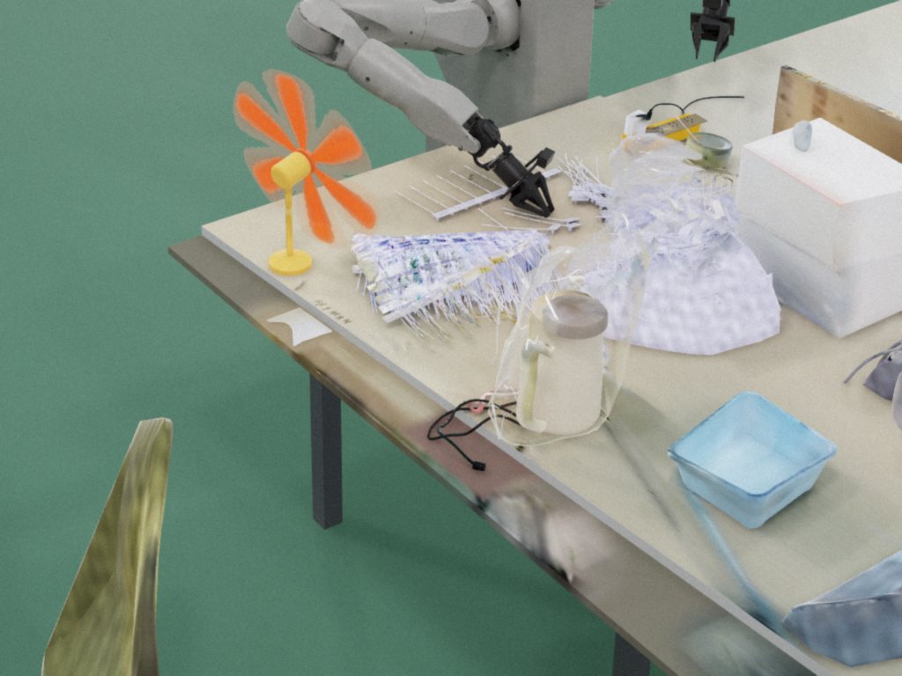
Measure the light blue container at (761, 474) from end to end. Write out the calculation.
Actual size ≈ 22.0 cm
Edges: (698, 423), (802, 493)
Size in the image = √((802 − 698)² + (493 − 423)²) = 125 px
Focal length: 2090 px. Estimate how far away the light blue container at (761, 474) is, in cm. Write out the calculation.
Depth = focal length × actual size ÷ size in the image = 2090 × 22.0 ÷ 125 = 367.8 cm
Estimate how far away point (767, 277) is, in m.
4.12
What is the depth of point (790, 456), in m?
3.75
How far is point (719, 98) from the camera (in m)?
5.01
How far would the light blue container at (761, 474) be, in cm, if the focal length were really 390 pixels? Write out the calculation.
Depth = focal length × actual size ÷ size in the image = 390 × 22.0 ÷ 125 = 68.6 cm
